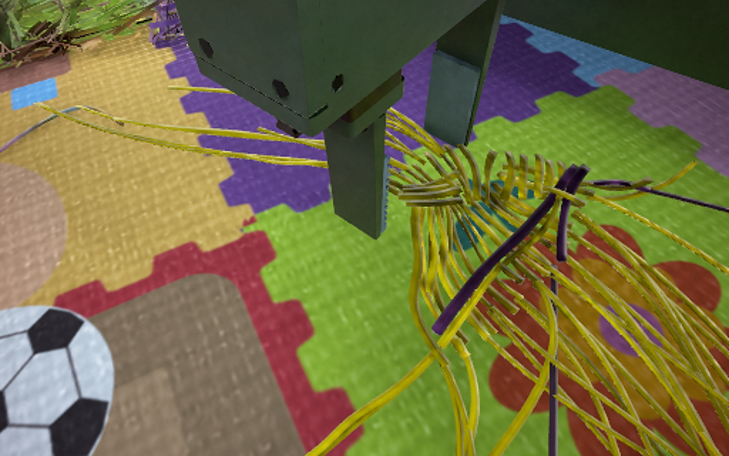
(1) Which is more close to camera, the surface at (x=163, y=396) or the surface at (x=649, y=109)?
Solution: the surface at (x=163, y=396)
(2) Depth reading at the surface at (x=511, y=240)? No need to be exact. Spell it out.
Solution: nineteen centimetres
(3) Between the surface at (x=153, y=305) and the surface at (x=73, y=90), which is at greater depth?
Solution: the surface at (x=73, y=90)
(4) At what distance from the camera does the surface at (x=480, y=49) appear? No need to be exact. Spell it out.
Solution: twenty centimetres
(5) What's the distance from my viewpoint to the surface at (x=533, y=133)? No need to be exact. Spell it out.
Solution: thirty-six centimetres
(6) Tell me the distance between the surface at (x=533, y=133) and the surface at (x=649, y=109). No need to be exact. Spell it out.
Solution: nine centimetres
